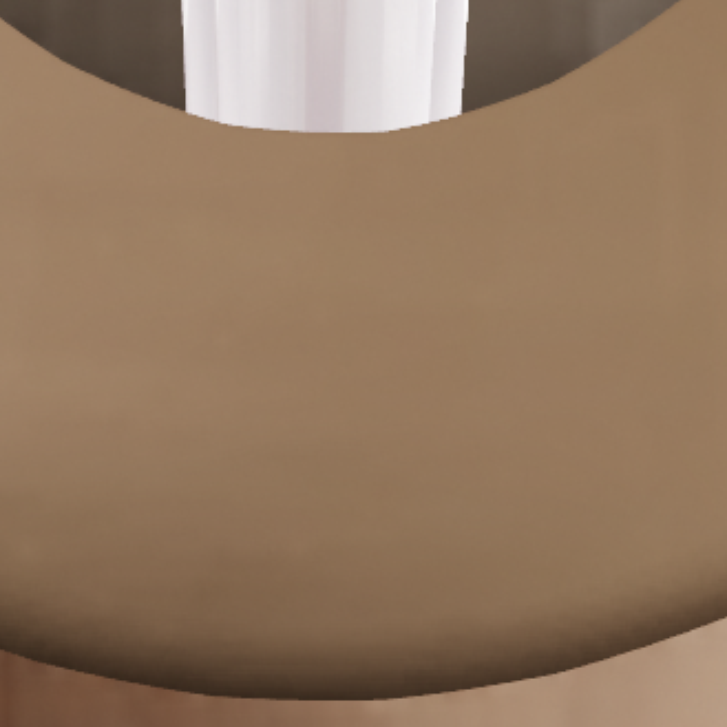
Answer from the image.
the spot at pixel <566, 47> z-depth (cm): 8.7
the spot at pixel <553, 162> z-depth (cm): 1.8
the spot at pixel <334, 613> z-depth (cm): 2.1
